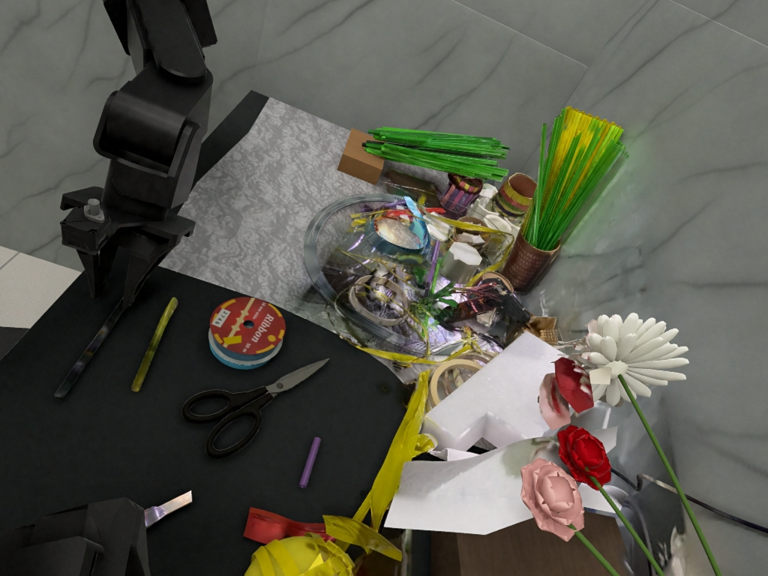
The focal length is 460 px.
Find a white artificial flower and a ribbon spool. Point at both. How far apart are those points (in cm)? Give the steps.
White artificial flower: at (623, 373), depth ≈ 37.1 cm
Ribbon spool: at (243, 343), depth ≈ 47.4 cm
Gap in the image plane ≈ 33.7 cm
Depth gap = 47.4 − 37.1 = 10.3 cm
Total distance = √(gap in the image plane² + depth gap²) = √(33.7² + 10.3²) = 35.2 cm
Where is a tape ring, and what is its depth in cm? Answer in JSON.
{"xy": [388, 283], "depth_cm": 67.3}
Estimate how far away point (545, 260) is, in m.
0.75
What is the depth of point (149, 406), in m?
0.43
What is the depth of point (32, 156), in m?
1.11
